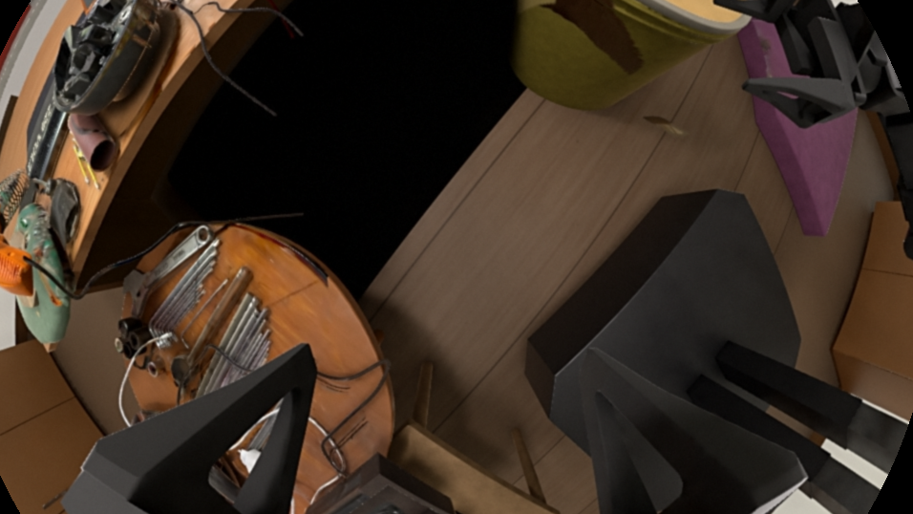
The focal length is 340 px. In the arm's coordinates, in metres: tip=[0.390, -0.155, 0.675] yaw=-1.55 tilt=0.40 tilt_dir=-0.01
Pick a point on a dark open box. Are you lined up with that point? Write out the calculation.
Dark open box: pixel (371, 489)
Going straight down, the gripper lands at: (447, 252)
Gap right in the image: about -0.085 m
Gap up in the image: about -0.250 m
Image right, in the arm's axes = (cos(yaw), sin(yaw)) = (cos(-1.55), sin(-1.55)) = (0.021, -1.000)
Image up, in the arm's axes = (-sin(yaw), cos(yaw)) = (1.000, 0.021)
Move = gap right * image right + gap up * image up = -0.085 * (0.021, -1.000) + (-0.250) * (1.000, 0.021) = (-0.252, 0.080) m
Target = tip + move = (0.390, -0.155) + (-0.252, 0.080) = (0.138, -0.075) m
Length of the move = sqrt((-0.252)^2 + 0.080^2) = 0.264 m
Lined up (within 0.02 m)? 0.264 >= 0.02, so no
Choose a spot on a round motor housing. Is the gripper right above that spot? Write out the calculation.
Round motor housing: pixel (125, 75)
Going straight down, the gripper lands at: (447, 252)
Gap right in the image: about -0.285 m
Gap up in the image: about 0.189 m
Image right, in the arm's axes = (cos(yaw), sin(yaw)) = (cos(-1.55), sin(-1.55)) = (0.021, -1.000)
Image up, in the arm's axes = (-sin(yaw), cos(yaw)) = (1.000, 0.021)
Move = gap right * image right + gap up * image up = -0.285 * (0.021, -1.000) + 0.189 * (1.000, 0.021) = (0.183, 0.289) m
Target = tip + move = (0.390, -0.155) + (0.183, 0.289) = (0.573, 0.134) m
Length of the move = sqrt(0.183^2 + 0.289^2) = 0.342 m
Lined up (within 0.02 m)? 0.342 >= 0.02, so no
